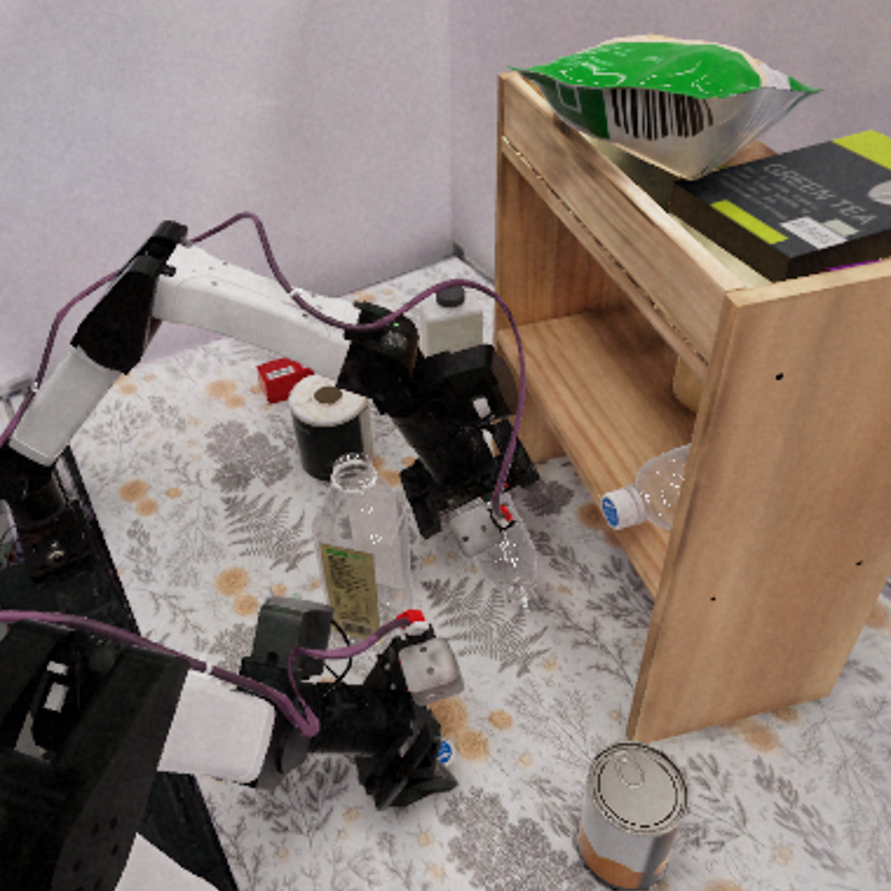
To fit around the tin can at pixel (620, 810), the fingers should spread 0.070 meters.
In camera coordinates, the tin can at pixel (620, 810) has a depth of 0.650 meters.
